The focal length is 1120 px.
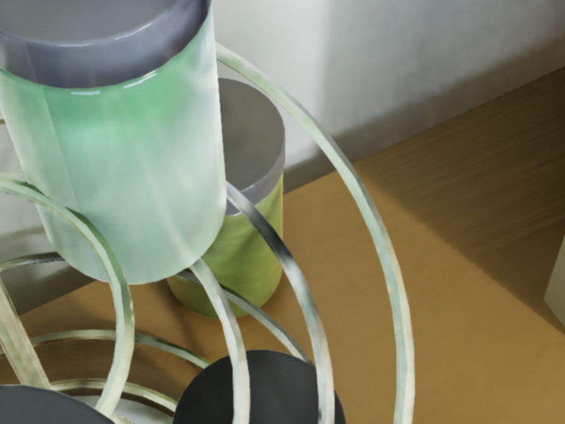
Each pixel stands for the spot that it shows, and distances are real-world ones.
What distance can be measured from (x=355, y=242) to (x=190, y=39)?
9.30 inches

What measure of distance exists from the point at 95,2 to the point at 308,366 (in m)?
0.14

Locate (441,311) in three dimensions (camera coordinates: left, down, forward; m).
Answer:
(-0.057, 0.036, 0.403)

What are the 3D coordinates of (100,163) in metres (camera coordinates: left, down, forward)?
(0.033, -0.009, 0.204)

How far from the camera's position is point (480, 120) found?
0.45 metres

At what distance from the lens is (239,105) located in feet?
1.12

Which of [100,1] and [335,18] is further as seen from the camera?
[335,18]

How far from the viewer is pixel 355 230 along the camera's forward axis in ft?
1.38

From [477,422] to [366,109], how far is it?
0.13 metres

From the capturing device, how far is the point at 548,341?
0.40 metres

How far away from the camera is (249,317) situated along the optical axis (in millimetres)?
401

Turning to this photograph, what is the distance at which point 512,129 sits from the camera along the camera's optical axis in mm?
443

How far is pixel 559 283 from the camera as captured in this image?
0.39 meters

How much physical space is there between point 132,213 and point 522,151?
0.25 metres

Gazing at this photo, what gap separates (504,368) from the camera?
0.39m

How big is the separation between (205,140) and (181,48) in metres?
0.04

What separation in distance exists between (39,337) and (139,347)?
0.115 ft

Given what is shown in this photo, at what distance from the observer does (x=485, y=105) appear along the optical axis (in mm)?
449

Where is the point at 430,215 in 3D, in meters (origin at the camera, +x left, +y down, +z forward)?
(-0.056, 0.001, 0.423)
